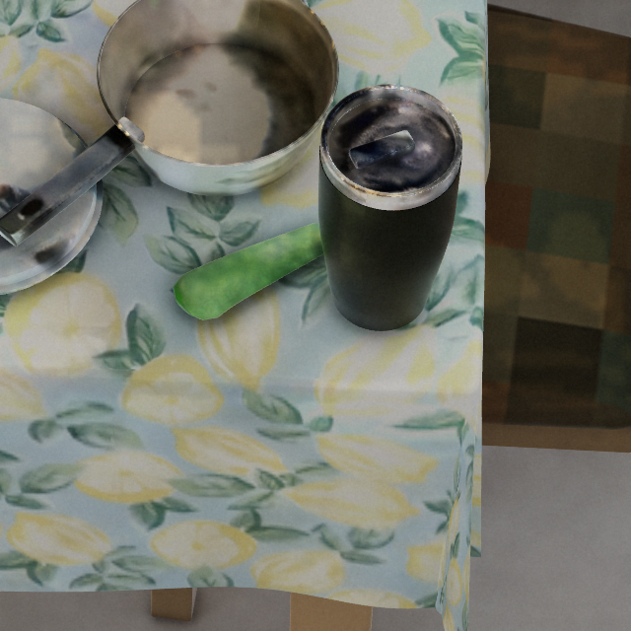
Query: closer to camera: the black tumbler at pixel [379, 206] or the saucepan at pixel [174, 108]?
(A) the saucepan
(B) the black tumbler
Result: (B)
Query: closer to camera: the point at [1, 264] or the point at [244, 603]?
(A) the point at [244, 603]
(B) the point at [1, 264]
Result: (B)
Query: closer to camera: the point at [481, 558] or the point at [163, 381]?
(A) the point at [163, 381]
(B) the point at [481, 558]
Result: (A)
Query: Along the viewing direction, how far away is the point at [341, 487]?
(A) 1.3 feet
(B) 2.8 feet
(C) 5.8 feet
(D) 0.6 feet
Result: (C)
